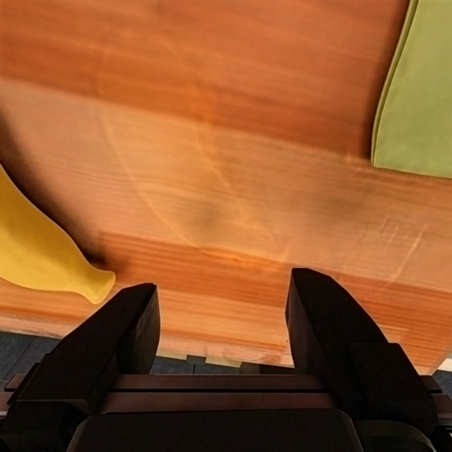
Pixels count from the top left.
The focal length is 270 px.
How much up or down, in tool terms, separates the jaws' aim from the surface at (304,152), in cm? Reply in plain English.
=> Around 4.5 centimetres up, I think.
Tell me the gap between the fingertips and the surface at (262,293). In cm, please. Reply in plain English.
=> Around 5.6 centimetres, I'd say.
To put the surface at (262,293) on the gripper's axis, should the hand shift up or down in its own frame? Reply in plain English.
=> You'd move down.
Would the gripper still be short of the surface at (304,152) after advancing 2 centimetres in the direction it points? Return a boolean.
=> True
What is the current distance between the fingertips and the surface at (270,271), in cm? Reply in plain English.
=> The gap is 5.0 centimetres.
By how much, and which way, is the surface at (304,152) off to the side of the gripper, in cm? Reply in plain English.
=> Best guess: 3.4 centimetres right.
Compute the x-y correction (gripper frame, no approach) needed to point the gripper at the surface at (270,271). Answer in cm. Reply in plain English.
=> Shift 2.5 centimetres right and 1.7 centimetres down.
